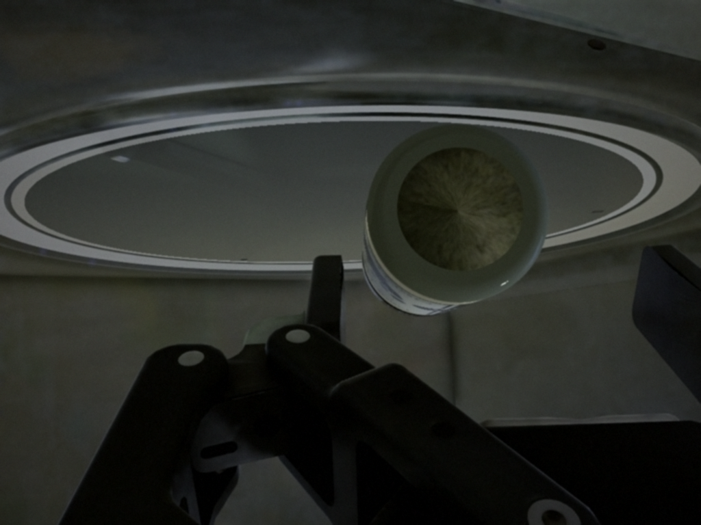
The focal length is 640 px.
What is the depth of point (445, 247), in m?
0.152
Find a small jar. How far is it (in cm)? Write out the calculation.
Pixel: (422, 232)
Edge pixels: (362, 245), (543, 185)
Size in the image = sqrt((543 - 362)^2 + (245 - 185)^2) = 191 px
Real size ≈ 4.6 cm
Depth = focal length * real size / size in the image = 640 * 4.6 / 191 = 15.4 cm
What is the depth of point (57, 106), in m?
0.140
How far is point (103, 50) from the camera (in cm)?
11.0
